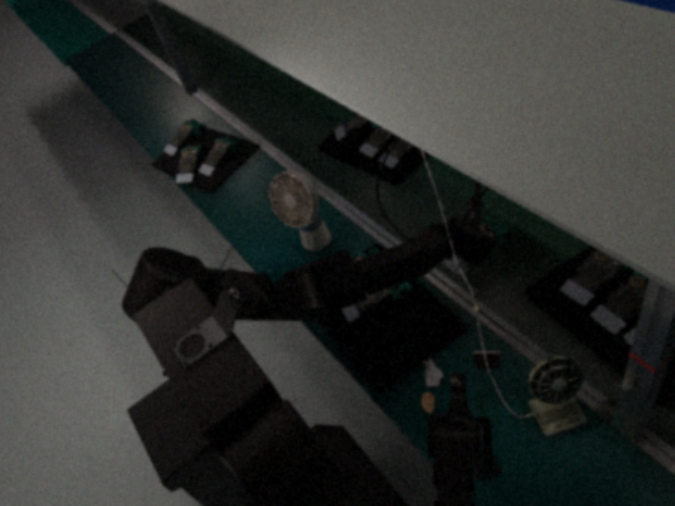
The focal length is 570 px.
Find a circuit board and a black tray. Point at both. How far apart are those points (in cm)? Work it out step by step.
Circuit board: at (187, 129), depth ≈ 211.3 cm
Black tray: at (393, 335), depth ≈ 133.9 cm
Offset in the image plane ≈ 89.1 cm
Depth offset = 211.3 - 133.9 = 77.4 cm
Distance = √(offset in the image plane² + depth offset²) = √(89.1² + 77.4²) = 118.0 cm
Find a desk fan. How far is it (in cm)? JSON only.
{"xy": [554, 372], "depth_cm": 101.0}
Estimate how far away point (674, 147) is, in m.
0.818
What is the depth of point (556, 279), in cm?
131.6
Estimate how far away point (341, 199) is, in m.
1.706
